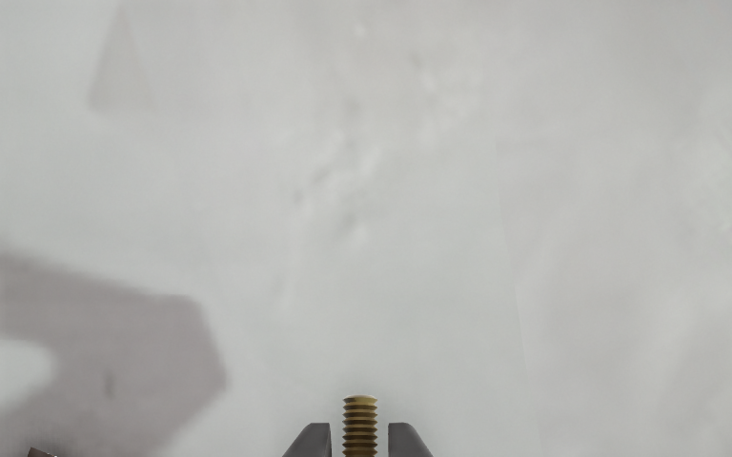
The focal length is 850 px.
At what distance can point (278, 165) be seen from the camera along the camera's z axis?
0.150m

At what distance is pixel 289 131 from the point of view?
0.491ft

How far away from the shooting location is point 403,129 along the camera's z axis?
0.490 feet

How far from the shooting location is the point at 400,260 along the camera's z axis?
0.492 feet

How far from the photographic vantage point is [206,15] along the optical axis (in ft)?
0.492

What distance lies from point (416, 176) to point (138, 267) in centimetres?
5.2

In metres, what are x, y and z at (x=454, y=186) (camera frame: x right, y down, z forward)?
(0.015, -0.007, 0.149)

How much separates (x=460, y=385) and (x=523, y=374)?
0.011 m

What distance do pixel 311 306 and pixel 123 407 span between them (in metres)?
0.038

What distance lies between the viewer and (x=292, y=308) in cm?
15.0

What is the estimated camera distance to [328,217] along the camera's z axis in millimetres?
150

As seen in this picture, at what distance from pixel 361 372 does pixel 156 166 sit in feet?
0.169

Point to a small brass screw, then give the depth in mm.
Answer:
[364,441], 114 mm

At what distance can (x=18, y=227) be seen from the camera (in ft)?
0.495

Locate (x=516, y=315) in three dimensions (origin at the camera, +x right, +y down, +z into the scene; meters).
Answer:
(0.026, 0.015, 0.150)
